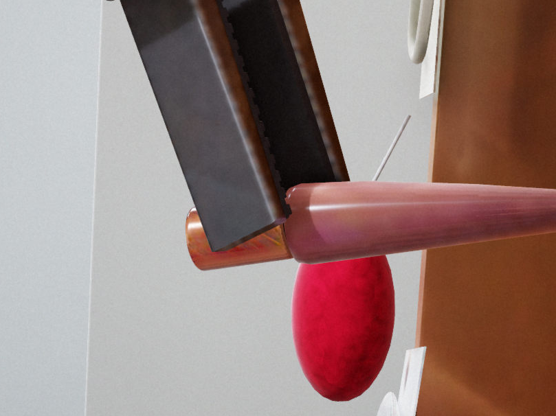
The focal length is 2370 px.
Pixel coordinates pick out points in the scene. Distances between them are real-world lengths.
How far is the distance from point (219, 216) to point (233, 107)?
2.6 centimetres

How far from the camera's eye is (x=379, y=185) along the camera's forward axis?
554 mm

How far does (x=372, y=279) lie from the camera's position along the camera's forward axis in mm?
1150

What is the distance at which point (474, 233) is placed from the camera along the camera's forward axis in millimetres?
546

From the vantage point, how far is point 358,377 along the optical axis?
115.7cm

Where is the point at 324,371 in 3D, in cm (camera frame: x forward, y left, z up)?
(115.7, -2.3, -8.0)

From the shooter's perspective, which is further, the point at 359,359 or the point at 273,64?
the point at 359,359

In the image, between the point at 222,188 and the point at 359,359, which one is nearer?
the point at 222,188

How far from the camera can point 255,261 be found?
567mm

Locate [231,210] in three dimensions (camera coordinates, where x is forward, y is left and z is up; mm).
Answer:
(554, 11, -1)

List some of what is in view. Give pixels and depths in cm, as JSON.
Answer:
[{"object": "pink lip gloss tube", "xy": [333, 216], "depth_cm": 55.3}]

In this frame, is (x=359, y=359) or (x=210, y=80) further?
(x=359, y=359)

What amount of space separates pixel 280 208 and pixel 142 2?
0.061 m

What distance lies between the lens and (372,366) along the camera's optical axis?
1.159m

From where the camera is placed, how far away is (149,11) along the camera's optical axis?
56.3cm

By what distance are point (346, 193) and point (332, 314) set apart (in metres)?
0.592

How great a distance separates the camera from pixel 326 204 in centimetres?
55.5

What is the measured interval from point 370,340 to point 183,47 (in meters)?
0.604
